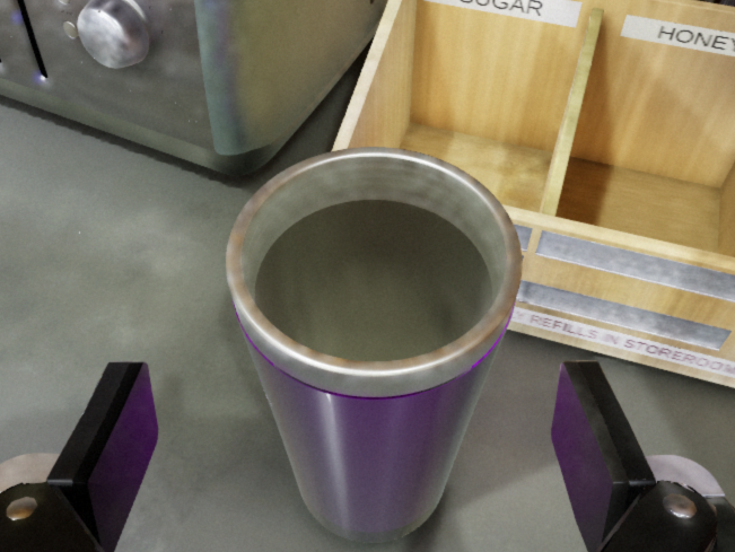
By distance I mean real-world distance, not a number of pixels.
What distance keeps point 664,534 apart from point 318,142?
0.385 meters

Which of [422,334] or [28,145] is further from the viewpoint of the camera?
[28,145]

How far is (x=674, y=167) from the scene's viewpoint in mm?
427

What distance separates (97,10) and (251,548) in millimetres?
255

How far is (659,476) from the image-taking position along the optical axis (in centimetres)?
12.6

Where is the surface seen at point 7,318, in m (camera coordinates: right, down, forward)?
(-0.187, 0.022, 0.383)

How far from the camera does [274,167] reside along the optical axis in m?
0.451

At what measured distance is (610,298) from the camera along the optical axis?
329 mm

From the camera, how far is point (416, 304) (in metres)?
0.278

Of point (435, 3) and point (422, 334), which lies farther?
point (435, 3)

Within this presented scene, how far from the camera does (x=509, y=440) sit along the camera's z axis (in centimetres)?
34.2

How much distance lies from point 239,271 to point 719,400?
262 mm

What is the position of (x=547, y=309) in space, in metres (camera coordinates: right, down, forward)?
(0.085, 0.016, 0.349)

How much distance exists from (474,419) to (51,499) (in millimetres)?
258

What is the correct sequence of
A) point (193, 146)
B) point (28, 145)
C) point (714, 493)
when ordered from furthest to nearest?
point (28, 145), point (193, 146), point (714, 493)

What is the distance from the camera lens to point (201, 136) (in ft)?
1.291

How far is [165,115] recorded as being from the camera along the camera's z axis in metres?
0.395

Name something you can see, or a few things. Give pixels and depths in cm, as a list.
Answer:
- purple tumbler [360,392]: 19.0 cm
